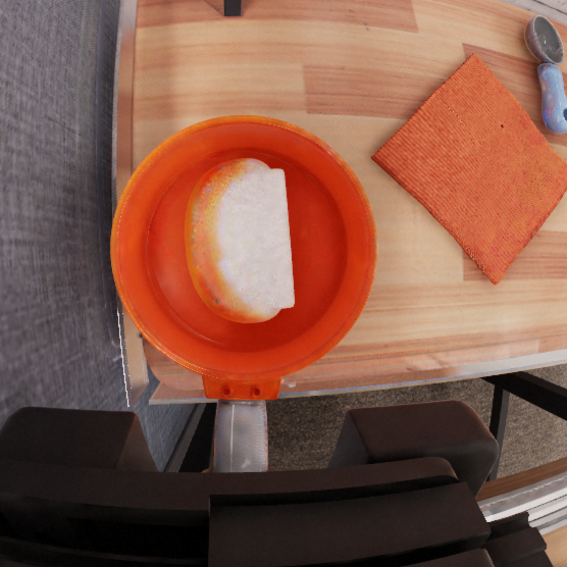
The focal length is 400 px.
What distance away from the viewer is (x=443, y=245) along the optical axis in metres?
0.207

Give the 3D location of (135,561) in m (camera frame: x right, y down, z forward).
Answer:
(-0.015, 0.029, 0.032)

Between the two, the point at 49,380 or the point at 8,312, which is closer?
the point at 8,312

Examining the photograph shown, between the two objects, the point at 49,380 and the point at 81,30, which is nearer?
the point at 49,380

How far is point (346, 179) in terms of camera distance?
133 mm

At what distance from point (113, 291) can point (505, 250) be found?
232mm

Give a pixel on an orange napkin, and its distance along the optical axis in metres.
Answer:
(453,160), 0.200 metres

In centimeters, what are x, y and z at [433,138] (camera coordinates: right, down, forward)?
(8.3, -8.0, 19.8)

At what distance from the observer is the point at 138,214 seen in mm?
138

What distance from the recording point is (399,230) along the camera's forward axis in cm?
20.3

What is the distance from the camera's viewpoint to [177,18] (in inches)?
7.20

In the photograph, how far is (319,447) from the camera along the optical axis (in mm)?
764

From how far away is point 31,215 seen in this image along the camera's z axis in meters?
0.137

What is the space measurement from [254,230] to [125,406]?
0.152m

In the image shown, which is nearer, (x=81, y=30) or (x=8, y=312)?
(x=8, y=312)

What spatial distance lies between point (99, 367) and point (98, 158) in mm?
121

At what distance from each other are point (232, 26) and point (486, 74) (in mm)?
154

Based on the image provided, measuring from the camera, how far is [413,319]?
8.13 inches
